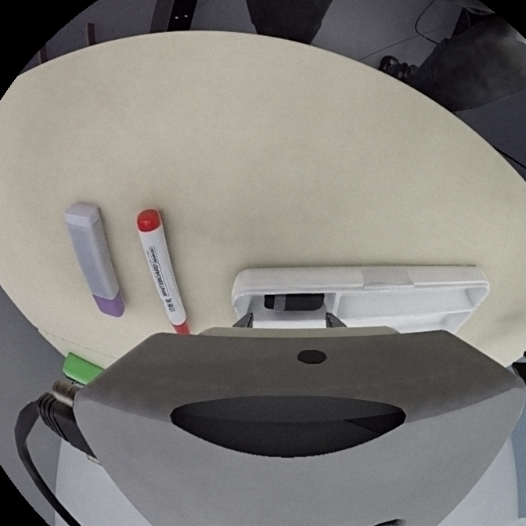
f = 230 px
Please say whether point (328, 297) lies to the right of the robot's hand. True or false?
True
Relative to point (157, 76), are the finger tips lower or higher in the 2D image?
Lower
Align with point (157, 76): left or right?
left
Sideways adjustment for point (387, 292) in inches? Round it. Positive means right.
+3
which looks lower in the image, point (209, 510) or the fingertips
Point (209, 510)
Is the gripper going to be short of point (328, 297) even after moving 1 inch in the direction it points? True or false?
False
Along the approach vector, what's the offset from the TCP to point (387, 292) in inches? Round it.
1
